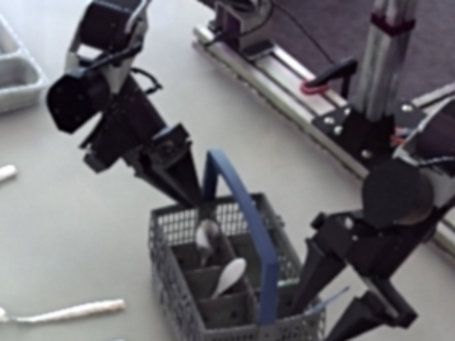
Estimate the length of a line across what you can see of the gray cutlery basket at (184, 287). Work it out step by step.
Real size ≈ 18.3 cm
Opposite edges: (161, 304), (293, 247)
Size in pixels = √((293 - 161)² + (304 - 247)²) = 144 px
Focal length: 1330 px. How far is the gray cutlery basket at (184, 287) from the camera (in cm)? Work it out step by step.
Distance = focal length × real size / size in pixels = 1330 × 18.3 / 144 = 169.0 cm
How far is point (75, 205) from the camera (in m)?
1.804
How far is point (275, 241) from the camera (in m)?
1.648
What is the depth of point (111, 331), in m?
1.642
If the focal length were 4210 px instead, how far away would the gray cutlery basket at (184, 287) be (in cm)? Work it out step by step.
Distance = focal length × real size / size in pixels = 4210 × 18.3 / 144 = 535.0 cm
